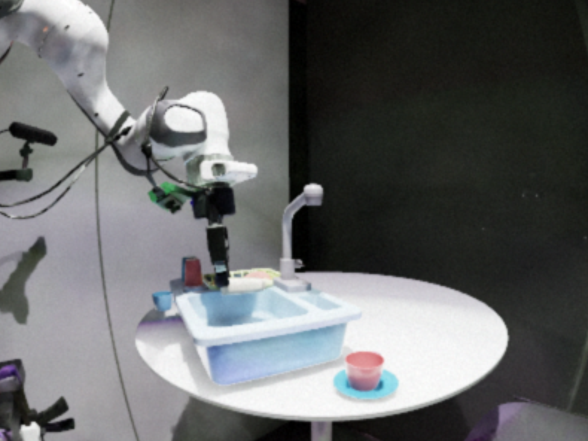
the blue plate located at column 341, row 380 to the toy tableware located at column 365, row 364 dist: 4.4 centimeters
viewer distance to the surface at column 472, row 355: 51.7 centimeters
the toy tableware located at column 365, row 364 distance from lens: 47.2 centimeters
